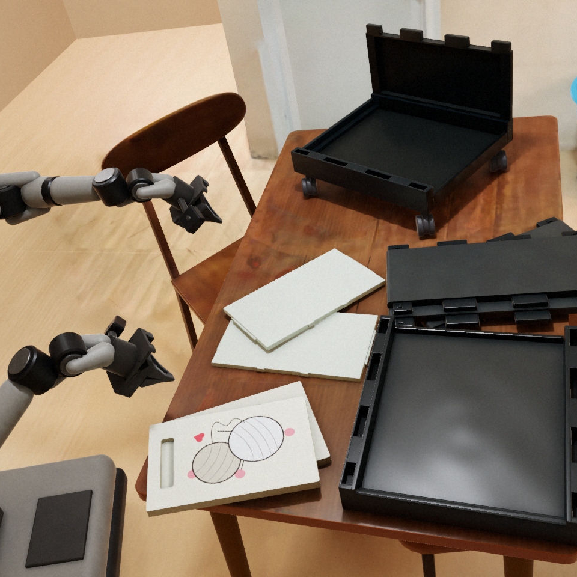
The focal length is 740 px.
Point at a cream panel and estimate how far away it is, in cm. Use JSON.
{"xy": [260, 461], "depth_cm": 117.1}
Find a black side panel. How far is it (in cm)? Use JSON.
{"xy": [546, 274], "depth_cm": 132.5}
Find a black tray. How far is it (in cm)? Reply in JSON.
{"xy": [509, 437], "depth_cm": 111.2}
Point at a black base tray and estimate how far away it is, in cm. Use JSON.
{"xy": [404, 168], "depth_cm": 162.2}
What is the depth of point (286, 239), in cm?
166.8
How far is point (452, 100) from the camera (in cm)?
171.0
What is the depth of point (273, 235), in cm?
169.0
